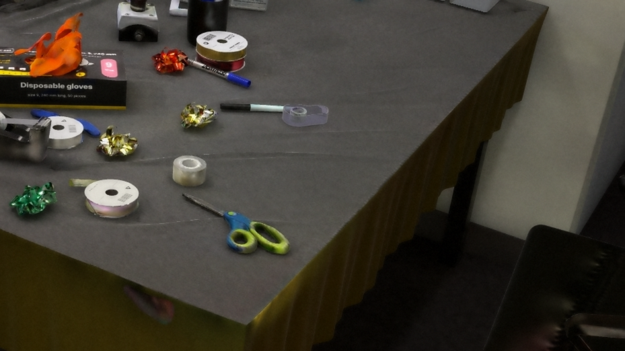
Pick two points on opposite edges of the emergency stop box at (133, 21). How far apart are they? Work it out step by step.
True size ≈ 8.3 cm
Edges: (116, 21), (157, 21)
Apparent size = 157 - 116 = 41 px
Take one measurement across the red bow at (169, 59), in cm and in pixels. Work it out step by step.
True size ≈ 6.6 cm
Edges: (153, 60), (187, 58)
Apparent size = √((187 - 153)² + (60 - 58)²) = 34 px
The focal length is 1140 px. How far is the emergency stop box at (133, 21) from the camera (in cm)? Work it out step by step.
Distance from the camera = focal length × true size / apparent size = 1140 × 8.3 / 41 = 230.8 cm
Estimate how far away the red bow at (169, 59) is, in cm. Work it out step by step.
Distance from the camera = focal length × true size / apparent size = 1140 × 6.6 / 34 = 221.3 cm
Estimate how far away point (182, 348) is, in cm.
162.1
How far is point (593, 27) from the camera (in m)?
2.682
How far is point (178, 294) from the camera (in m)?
1.583
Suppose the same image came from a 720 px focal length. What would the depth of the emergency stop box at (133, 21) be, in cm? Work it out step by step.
Distance from the camera = focal length × true size / apparent size = 720 × 8.3 / 41 = 145.8 cm
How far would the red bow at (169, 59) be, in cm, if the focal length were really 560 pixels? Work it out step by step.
Distance from the camera = focal length × true size / apparent size = 560 × 6.6 / 34 = 108.7 cm
